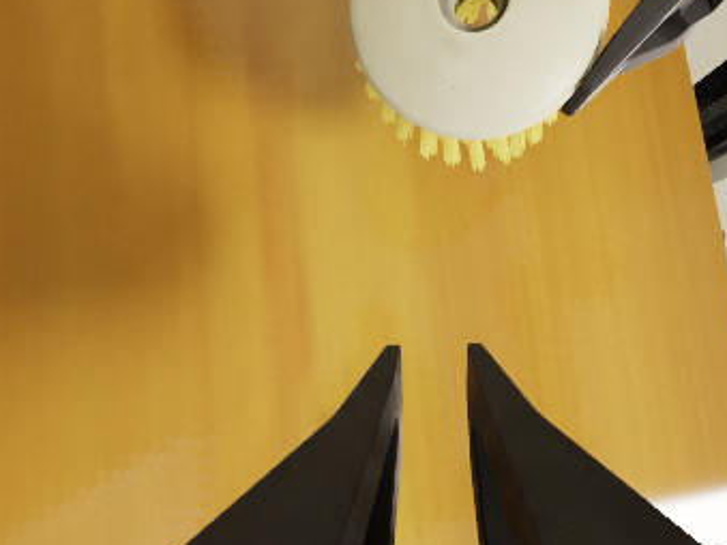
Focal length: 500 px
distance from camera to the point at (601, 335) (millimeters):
220
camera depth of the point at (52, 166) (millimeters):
237
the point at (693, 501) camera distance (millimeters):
210
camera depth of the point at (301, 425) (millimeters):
221
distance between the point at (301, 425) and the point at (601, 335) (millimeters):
140
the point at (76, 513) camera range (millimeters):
221
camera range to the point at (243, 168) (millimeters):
234
